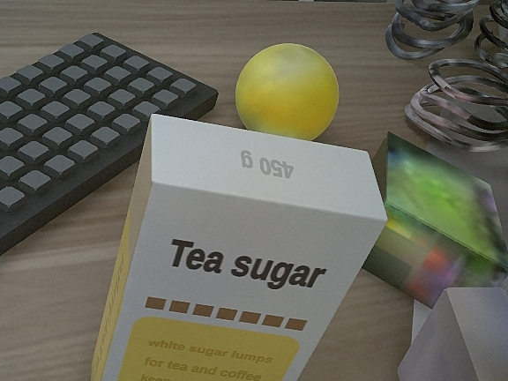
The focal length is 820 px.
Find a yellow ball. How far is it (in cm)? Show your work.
Pixel: (291, 99)
Opposite edges: (237, 81), (338, 98)
Size in the image = √((338 − 237)² + (98 − 81)²) = 102 px
Physical size ≈ 7.0 cm
Distance from the camera = focal length × physical size / size in the image = 820 × 7.0 / 102 = 56.3 cm
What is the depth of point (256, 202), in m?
0.290
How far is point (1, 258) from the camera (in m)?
0.469
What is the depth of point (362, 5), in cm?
78.0
